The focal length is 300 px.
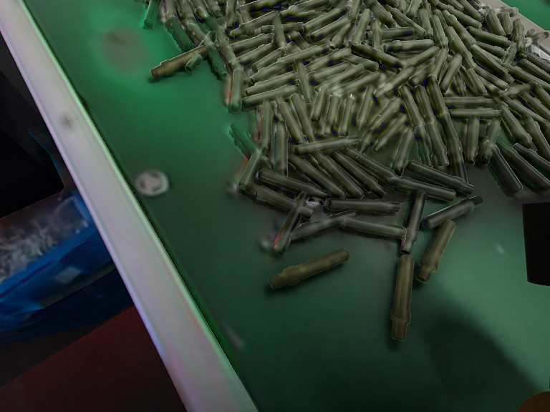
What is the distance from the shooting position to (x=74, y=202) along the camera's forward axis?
2.116 ft

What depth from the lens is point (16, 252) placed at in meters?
0.590

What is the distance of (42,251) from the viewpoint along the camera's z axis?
59.5 centimetres

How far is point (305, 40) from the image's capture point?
0.179 metres

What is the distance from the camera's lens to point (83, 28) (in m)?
0.173

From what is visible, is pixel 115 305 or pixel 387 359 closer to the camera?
pixel 387 359

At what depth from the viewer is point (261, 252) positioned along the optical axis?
0.124m

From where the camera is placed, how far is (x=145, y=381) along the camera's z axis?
0.352 m

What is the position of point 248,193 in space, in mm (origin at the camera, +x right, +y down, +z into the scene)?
(-12, -6, 135)

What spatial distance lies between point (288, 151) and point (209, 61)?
75 mm

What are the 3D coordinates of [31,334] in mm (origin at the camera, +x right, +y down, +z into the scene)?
(-535, 283, 662)

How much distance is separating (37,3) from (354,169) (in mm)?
210

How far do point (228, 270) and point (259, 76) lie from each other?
0.345ft

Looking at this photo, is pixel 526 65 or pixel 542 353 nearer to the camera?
pixel 542 353

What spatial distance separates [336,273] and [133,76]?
0.145 metres

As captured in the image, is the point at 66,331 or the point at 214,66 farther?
the point at 66,331

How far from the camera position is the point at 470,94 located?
0.555 feet
